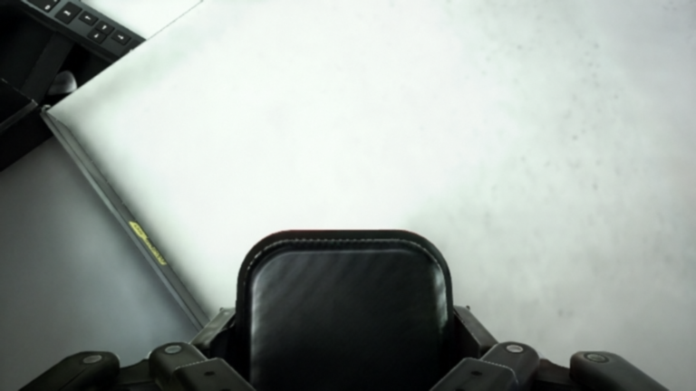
### Work out which of the spot at (586, 357) and the spot at (193, 276) is closer to the camera. Answer in a sentence.
The spot at (586, 357) is closer to the camera.

### Distance of the spot at (56, 41) from the lens? Tell me briefly.
Depth: 36.4cm.

### please estimate depth for the spot at (691, 160)
Answer in a sentence.
That's 24.3cm.

### The spot at (594, 9) — depth? Answer in a sentence.
It's 25.8cm away.

### From this vantage point, how far off is the spot at (450, 59)? Tell me briefly.
Depth: 25.1cm.

### How far is the spot at (56, 41) to the spot at (586, 357)? Tell me briefly.
42.4cm or so.

### I'd like the distance from the camera to the spot at (495, 263). Tell me briefly.
Looks like 23.2cm.

